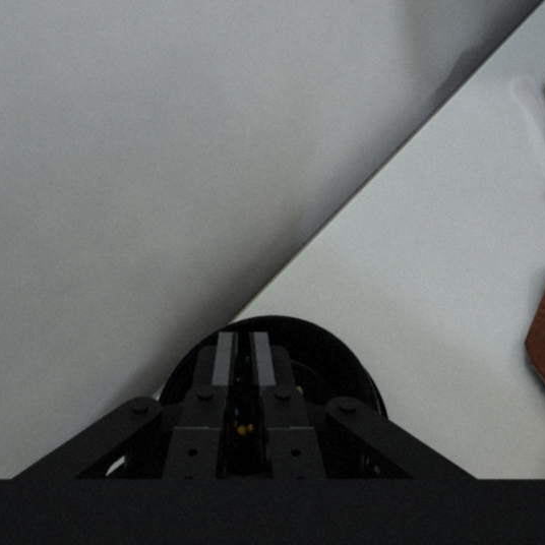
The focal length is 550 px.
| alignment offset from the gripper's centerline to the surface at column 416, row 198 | Right 11 centimeters, up 3 centimeters |
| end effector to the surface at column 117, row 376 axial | 5 centimeters |
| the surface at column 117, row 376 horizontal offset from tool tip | Left 6 centimeters |
